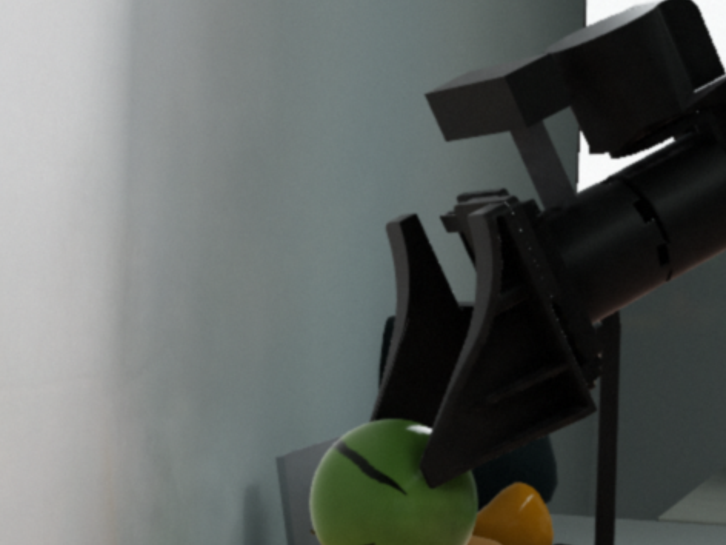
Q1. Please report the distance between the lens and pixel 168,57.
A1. Approximately 6.0 feet.

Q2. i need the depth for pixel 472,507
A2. Its depth is about 3.4 feet.

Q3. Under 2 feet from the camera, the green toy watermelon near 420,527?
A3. no

